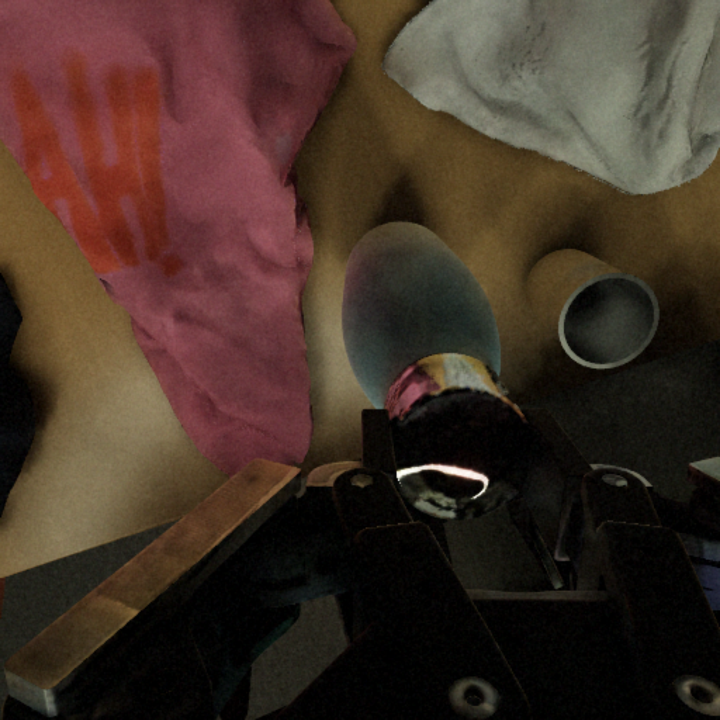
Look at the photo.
If you measured from the camera, would the bottle at (416, 319) or the cup at (566, 297) be closer?
the bottle
Report the depth value at the surface at (315, 249). Roughly is fine.
0.42 metres
What distance separates the surface at (245, 504) from the camera? Roughly is fine.
0.11 metres
How much farther away does the surface at (467, 584) sit than the surface at (633, 350)? Roughly is fine.
1.10 metres
Find the depth of the surface at (345, 59). Roughly is fine.
0.37 metres
The surface at (532, 445) — depth? Roughly is fine.
0.16 metres
Based on this photo, what's the distance between the cup at (566, 297) and the surface at (345, 59)? Roughly is fine.
0.19 metres
From the camera, how far is the surface at (553, 547)? Roughly is fine.
0.14 metres
